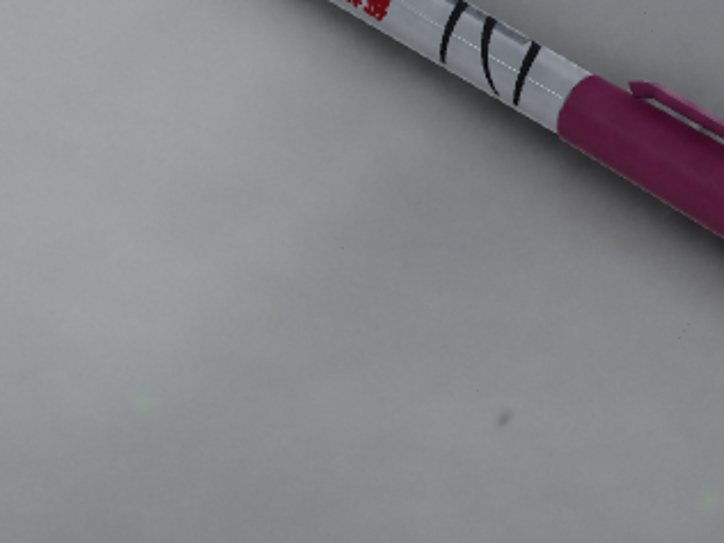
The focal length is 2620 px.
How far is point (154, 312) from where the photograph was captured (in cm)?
37.5

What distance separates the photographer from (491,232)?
1.254ft

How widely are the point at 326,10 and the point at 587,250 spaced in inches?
2.48

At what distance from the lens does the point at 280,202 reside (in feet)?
1.270

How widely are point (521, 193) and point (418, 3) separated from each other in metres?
0.034

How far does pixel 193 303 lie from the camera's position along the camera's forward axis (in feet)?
1.233

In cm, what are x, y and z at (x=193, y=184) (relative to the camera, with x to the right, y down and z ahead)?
(-2.5, -1.3, 39.0)

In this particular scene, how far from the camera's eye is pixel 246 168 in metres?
0.392

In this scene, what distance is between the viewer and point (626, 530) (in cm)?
34.9

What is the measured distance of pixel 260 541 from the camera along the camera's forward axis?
0.350 m

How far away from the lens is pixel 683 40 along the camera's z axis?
0.406 m

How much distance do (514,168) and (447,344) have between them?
3.4cm

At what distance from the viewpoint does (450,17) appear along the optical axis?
0.394 metres

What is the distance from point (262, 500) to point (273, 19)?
0.090 m

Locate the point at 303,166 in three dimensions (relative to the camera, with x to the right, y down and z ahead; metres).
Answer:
(-0.009, -0.016, 0.392)

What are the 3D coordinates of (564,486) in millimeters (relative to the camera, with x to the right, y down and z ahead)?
(27, 29, 354)
